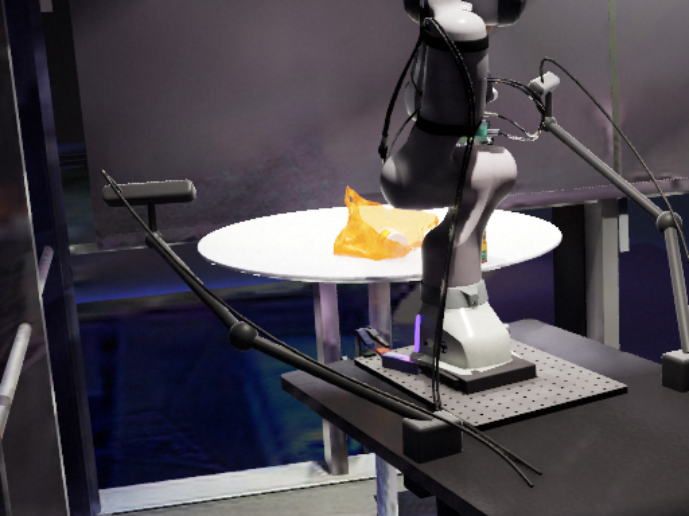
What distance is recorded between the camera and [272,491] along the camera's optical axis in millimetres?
3945

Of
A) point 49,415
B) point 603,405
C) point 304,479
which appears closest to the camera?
point 603,405

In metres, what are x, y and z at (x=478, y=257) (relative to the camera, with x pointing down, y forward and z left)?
(-0.001, 2.073, -0.243)

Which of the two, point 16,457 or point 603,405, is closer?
point 603,405

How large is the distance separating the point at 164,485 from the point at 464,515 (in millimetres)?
2613

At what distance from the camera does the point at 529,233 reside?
2.828 metres

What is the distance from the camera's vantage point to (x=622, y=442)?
5.708 ft

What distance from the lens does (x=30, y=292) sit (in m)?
2.769

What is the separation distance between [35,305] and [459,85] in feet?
4.367

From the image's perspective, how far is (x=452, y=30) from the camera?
75.18 inches

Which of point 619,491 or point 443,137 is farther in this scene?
point 443,137

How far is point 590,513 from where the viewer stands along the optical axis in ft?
4.967

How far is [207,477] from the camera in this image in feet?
13.402

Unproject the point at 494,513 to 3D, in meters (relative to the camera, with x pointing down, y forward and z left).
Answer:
(0.346, 1.539, -0.202)

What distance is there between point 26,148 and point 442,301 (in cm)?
203.3

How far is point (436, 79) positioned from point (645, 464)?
0.728 m

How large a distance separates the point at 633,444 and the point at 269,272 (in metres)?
1.022

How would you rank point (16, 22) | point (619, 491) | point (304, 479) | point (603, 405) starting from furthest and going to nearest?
point (304, 479) > point (16, 22) > point (603, 405) > point (619, 491)

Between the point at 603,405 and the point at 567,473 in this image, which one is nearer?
the point at 567,473

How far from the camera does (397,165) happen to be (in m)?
2.002

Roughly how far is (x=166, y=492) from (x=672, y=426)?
2.535 metres

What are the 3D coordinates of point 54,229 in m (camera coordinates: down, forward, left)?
(-0.091, 3.596, 0.914)

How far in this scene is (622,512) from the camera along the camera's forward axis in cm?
150.9
